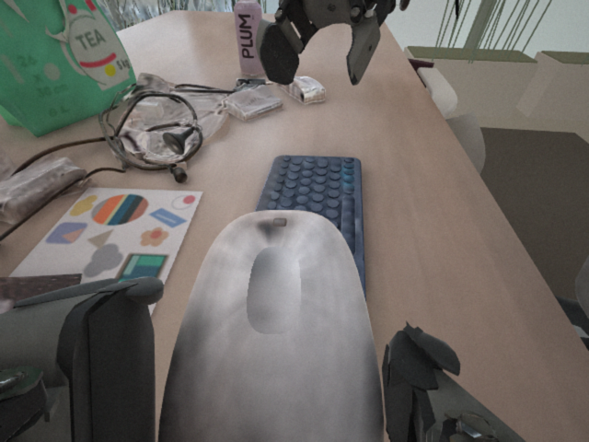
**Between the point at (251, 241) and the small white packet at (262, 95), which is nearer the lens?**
point at (251, 241)

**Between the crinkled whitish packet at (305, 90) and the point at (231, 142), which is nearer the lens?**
point at (231, 142)

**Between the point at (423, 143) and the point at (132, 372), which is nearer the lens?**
point at (132, 372)

